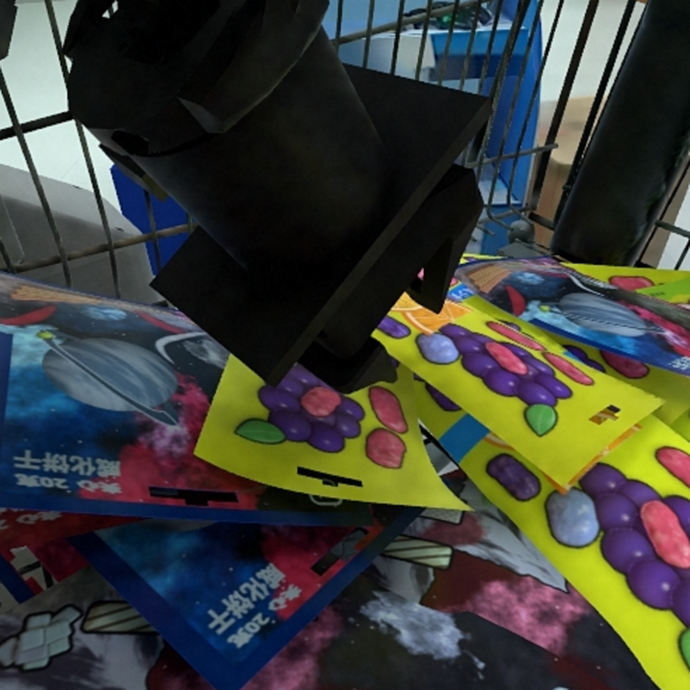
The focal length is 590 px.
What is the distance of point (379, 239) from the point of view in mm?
163

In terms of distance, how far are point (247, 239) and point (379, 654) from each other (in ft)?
0.441

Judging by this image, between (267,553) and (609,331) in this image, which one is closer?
(267,553)

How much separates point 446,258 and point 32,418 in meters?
0.146

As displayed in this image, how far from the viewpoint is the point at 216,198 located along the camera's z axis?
0.456ft

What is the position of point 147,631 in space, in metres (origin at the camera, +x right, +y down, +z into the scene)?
(-0.061, 0.088, 0.182)

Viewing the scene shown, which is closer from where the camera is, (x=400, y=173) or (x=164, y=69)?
(x=164, y=69)

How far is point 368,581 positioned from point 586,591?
0.081m

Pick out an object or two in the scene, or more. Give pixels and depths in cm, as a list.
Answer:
- grey wire shopping cart [525, 233]: 59.5 cm
- black cylinder [603, 216]: 46.1 cm
- dark blue packet [652, 340]: 33.1 cm

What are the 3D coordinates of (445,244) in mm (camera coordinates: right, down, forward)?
(33, -33, 195)

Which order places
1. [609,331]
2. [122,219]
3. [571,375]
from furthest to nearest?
[122,219]
[609,331]
[571,375]

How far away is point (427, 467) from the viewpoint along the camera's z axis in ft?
0.816

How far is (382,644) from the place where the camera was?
19.3 cm

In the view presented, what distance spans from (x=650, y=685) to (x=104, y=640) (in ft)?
0.577

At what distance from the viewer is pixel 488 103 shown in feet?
0.554

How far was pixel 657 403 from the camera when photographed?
28.8 centimetres

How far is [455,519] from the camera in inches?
9.93

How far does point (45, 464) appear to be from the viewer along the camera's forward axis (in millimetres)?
170
